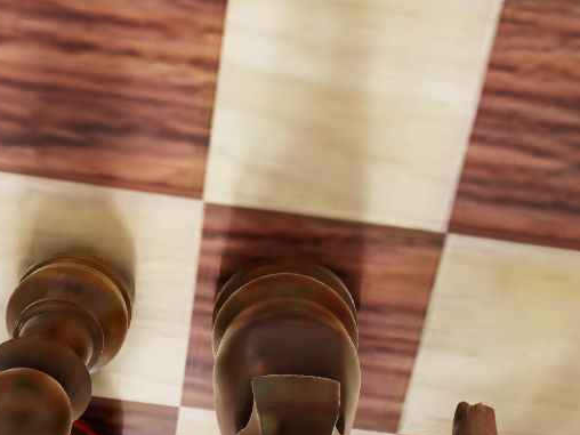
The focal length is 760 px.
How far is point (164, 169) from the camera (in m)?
0.092
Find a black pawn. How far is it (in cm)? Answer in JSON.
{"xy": [50, 306], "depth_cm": 8.7}
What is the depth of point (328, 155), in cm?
9.1
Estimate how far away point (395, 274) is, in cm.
9.6
